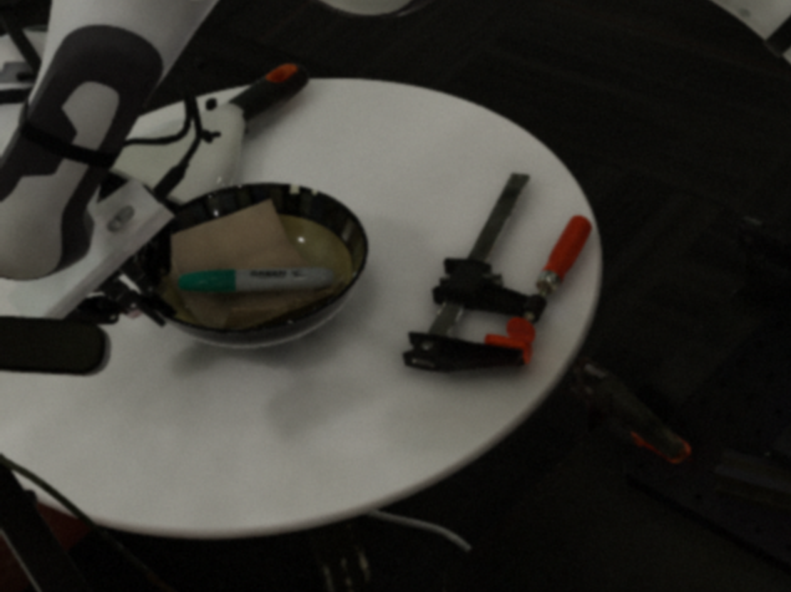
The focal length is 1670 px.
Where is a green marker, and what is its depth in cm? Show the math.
Position in the image: (311, 281)
Endpoints: (236, 279), (334, 279)
Span in pixels = 334 − 236 = 98 px
Real span ≈ 8.5 cm
Depth = focal length × real span ÷ span in pixels = 1670 × 8.5 ÷ 98 = 144.8 cm
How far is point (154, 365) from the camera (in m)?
1.45
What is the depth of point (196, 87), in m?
3.05
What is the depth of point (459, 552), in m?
2.21
